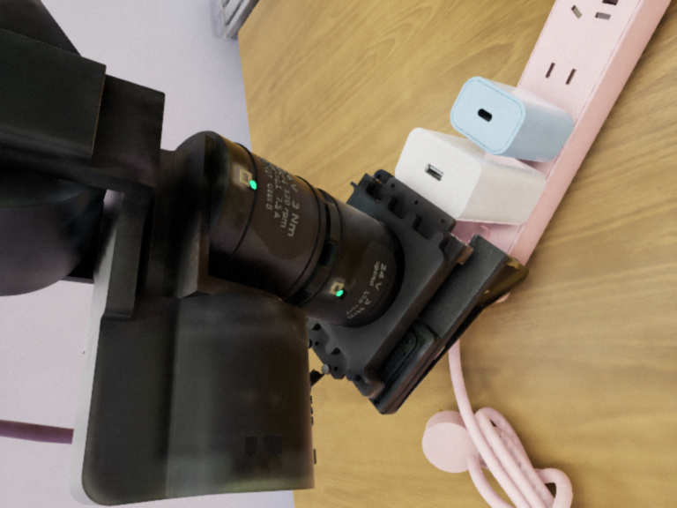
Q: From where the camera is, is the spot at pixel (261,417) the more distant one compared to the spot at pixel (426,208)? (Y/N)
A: N
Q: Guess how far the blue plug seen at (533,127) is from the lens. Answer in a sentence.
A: The distance from the camera to the blue plug seen at (533,127) is 0.219 m.
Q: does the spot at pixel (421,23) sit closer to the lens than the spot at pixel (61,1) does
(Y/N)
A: Y
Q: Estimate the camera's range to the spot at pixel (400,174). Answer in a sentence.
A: The range from the camera to the spot at pixel (400,174) is 0.258 m.
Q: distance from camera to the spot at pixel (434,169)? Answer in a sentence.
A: The depth at the spot at pixel (434,169) is 0.241 m.
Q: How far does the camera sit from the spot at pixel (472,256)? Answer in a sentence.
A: The distance between the lens and the spot at pixel (472,256) is 0.228 m.
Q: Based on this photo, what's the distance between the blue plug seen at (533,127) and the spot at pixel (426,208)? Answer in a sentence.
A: The spot at pixel (426,208) lies at a distance from the blue plug seen at (533,127) of about 0.062 m.
